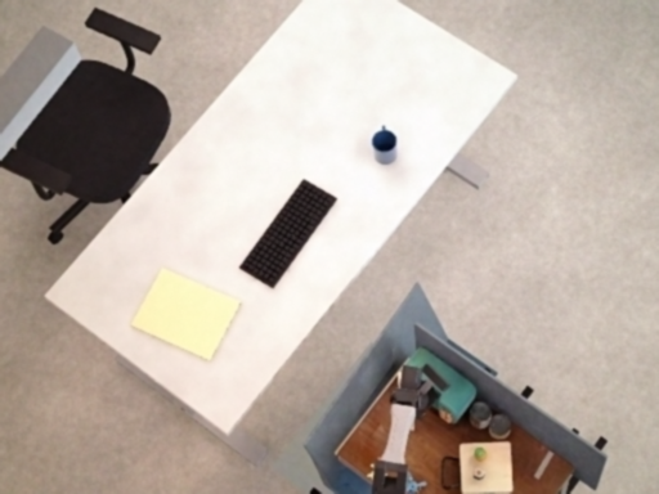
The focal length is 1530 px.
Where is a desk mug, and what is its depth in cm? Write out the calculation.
Location: (380, 140)
Edge pixels: (384, 125), (384, 164)
Apparent size = 164 − 125 = 39 px
Physical size ≈ 12.4 cm
Distance from the camera = focal length × physical size / apparent size = 1530 × 12.4 / 39 = 486.5 cm
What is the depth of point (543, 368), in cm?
531.4
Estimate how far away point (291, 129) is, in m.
4.94
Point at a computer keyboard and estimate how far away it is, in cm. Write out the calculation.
Location: (269, 250)
Edge pixels: (256, 278), (320, 188)
Apparent size = √((320 − 256)² + (278 − 188)²) = 110 px
Physical size ≈ 35.5 cm
Distance from the camera = focal length × physical size / apparent size = 1530 × 35.5 / 110 = 493.8 cm
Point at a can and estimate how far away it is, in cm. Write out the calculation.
Location: (497, 430)
Edge pixels: (500, 414), (500, 439)
Apparent size = 439 − 414 = 25 px
Physical size ≈ 7.5 cm
Distance from the camera = focal length × physical size / apparent size = 1530 × 7.5 / 25 = 459.0 cm
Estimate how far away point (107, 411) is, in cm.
538.1
